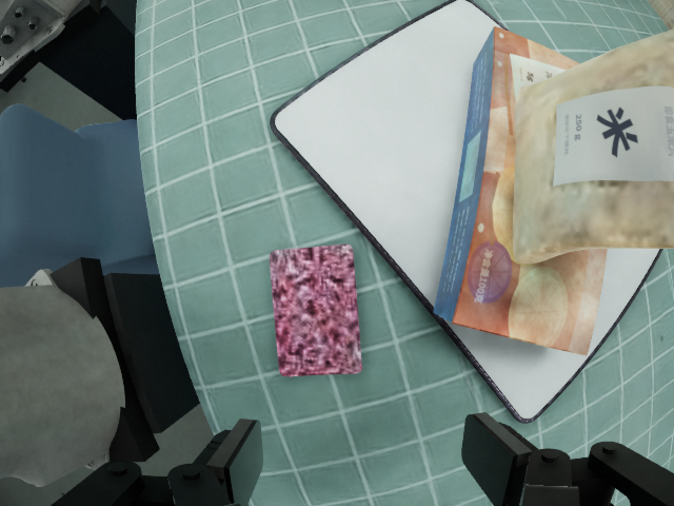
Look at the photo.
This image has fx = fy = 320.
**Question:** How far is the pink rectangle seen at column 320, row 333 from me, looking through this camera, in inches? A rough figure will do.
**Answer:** 8 inches, roughly.

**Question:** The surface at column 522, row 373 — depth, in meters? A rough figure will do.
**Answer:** Close to 0.19 meters.

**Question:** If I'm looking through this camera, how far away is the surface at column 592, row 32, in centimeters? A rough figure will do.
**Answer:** About 22 centimeters from the camera.

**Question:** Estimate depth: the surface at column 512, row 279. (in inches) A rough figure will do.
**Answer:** The surface at column 512, row 279 sits about 6 inches away.

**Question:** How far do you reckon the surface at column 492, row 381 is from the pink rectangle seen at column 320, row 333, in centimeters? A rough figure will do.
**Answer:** About 12 centimeters.

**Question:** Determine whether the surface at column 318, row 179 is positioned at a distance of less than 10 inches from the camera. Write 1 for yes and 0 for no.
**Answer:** 1

